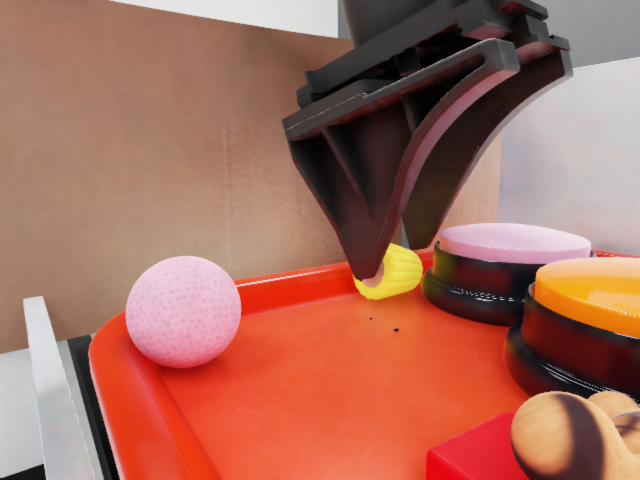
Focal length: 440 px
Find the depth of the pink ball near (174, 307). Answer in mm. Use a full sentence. Measured from the camera, the pink ball near (174, 307) is 143 mm away.
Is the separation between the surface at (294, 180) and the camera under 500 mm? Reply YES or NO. YES
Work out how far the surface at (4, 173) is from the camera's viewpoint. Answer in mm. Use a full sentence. The scene depth at the surface at (4, 173) is 225 mm.
